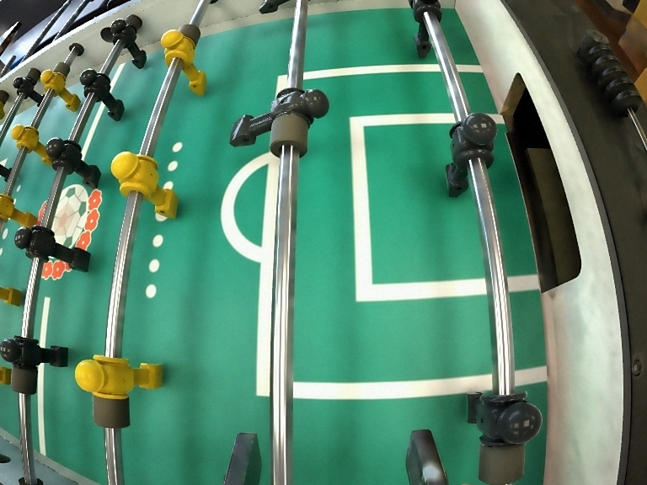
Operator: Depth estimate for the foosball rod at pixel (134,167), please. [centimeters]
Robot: Looks like 25.8 centimeters.
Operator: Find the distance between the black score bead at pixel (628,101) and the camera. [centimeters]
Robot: That's 16.6 centimeters.
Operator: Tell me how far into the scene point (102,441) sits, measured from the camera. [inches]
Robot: Looks like 11.0 inches.
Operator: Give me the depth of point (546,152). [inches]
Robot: It's about 13.9 inches away.
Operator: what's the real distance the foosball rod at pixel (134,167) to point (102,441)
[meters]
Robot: About 0.309 meters, straight-line.
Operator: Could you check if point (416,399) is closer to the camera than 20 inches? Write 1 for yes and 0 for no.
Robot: 1
